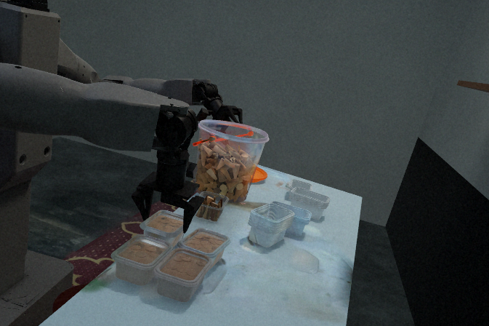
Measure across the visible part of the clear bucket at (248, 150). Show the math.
Real size ≈ 17.0 cm
Edge pixels: (197, 152), (256, 168)
Size in the image = √((256 − 197)² + (168 − 152)²) = 61 px
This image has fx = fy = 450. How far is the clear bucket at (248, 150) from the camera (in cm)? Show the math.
Distance = focal length × real size / size in the image = 450 × 17.0 / 61 = 125.4 cm
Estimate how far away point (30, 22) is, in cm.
112.6
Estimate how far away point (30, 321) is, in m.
1.43
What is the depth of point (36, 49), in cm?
117.8
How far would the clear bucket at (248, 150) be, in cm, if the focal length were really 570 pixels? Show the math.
Distance = focal length × real size / size in the image = 570 × 17.0 / 61 = 158.9 cm
